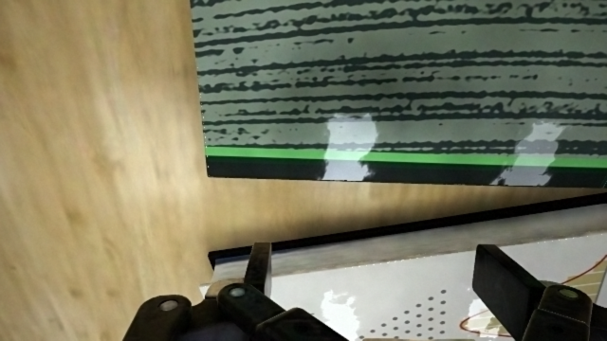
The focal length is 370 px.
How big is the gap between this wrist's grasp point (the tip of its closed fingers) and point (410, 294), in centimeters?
5.9

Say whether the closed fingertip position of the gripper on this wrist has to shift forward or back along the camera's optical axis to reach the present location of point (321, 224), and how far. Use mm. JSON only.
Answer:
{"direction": "forward", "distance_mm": 49}

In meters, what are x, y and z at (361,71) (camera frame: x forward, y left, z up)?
(0.144, -0.023, 0.038)

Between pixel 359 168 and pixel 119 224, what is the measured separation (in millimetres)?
145

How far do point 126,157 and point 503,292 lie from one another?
182 millimetres

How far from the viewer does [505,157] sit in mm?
165

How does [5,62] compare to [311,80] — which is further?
[5,62]

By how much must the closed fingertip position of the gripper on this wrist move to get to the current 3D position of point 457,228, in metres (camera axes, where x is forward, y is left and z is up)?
(0.045, -0.060, 0.003)

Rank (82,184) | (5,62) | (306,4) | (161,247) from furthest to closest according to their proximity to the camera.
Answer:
(161,247) > (82,184) > (5,62) > (306,4)

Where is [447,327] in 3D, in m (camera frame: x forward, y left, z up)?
(0.223, -0.086, -0.094)

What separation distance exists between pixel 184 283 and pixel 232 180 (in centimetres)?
8.7

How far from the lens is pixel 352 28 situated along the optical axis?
0.445 feet

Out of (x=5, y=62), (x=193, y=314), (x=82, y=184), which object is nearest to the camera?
(x=193, y=314)

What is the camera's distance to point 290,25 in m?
0.134

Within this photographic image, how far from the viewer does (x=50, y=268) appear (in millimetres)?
231

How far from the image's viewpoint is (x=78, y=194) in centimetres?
20.5

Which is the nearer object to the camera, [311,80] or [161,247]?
[311,80]

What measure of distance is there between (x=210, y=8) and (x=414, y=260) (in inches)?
6.01

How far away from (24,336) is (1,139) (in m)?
0.160

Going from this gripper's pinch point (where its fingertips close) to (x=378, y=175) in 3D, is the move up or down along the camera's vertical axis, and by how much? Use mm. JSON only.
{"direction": "up", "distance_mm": 34}

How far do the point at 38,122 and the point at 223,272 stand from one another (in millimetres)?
123

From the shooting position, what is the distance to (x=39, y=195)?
8.04 inches

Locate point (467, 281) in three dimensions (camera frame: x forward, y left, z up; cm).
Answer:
(20.4, -9.0, -6.1)

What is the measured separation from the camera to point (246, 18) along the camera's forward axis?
133 mm

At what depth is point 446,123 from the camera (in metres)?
0.156

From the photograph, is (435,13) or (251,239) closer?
(435,13)

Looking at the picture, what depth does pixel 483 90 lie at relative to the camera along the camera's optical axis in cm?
14.9
